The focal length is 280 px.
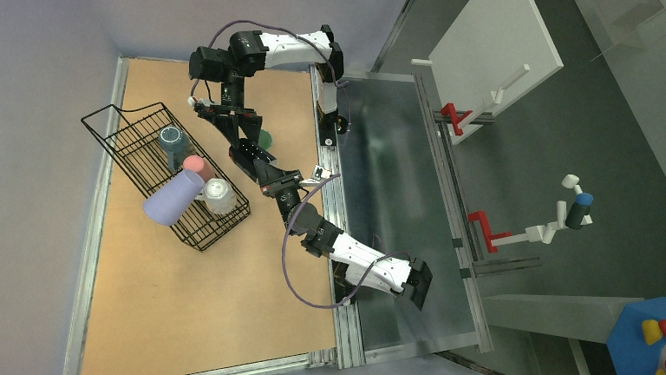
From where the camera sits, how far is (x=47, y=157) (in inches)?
28.01

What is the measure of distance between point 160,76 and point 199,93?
15.3 centimetres

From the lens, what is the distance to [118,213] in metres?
0.895

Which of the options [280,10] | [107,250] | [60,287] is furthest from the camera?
[280,10]

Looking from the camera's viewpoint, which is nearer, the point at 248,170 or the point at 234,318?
the point at 248,170

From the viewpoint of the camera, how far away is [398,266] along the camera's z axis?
614 mm

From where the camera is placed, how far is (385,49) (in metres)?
1.219

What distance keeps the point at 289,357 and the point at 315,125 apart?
0.860 m

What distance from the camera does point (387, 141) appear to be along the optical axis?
1.235 m

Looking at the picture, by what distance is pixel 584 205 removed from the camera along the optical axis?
77.6 centimetres

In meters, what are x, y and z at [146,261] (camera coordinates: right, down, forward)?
(-0.582, 0.231, 0.870)

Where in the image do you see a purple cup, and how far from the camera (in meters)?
[163,201], 0.655 meters

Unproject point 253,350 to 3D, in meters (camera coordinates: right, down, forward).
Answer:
(-0.244, 0.501, 0.860)

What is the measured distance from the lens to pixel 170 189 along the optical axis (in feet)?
2.152

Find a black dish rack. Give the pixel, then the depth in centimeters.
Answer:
(169, 177), 83.2 centimeters

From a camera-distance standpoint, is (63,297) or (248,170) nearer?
(248,170)

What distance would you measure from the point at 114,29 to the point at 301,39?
0.806 meters

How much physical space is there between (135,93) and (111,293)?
702mm

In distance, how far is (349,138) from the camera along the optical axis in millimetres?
1195

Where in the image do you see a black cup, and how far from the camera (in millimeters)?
(248, 167), 698 millimeters
